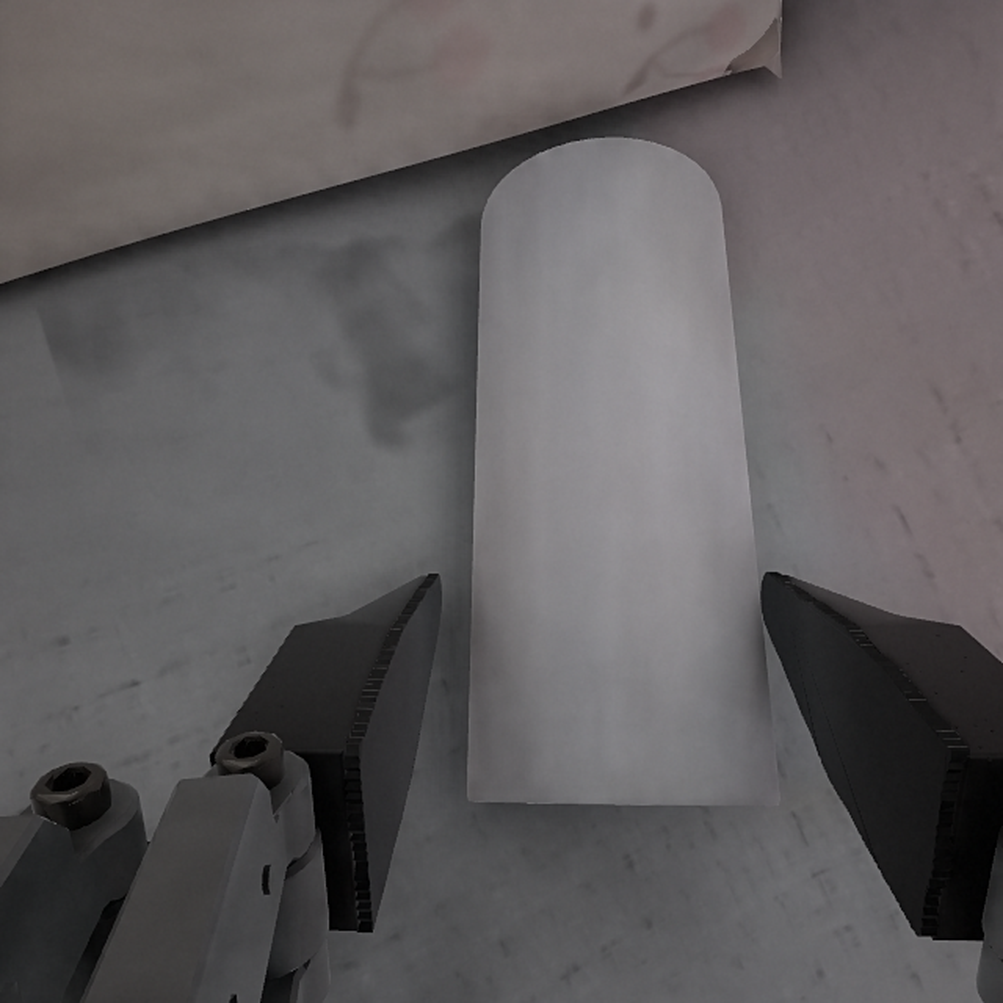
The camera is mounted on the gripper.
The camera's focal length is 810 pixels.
Q1. gripper aperture needed for the white paper tube at (571, 701)?
A: 3 centimeters
B: 6 centimeters
C: 2 centimeters
D: 4 centimeters
A1. D

Q2. From this vantage point, how far off is the white paper tube at (571, 701)?
A: 16 centimeters
B: 10 centimeters
C: 27 centimeters
D: 6 centimeters
A2. B

